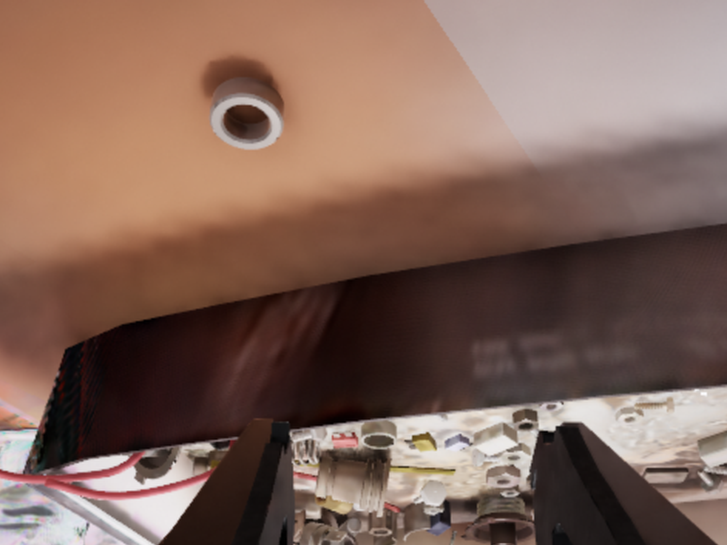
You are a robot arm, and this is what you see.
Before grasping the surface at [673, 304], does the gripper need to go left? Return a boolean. false
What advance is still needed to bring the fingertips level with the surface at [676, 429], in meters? 0.194 m
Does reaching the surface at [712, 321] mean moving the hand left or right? right
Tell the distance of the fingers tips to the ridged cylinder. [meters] 0.289 m
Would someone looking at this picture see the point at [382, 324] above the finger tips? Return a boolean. true
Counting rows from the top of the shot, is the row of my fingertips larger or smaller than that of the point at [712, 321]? larger
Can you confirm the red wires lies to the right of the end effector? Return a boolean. false
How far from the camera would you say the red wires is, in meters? 0.276 m
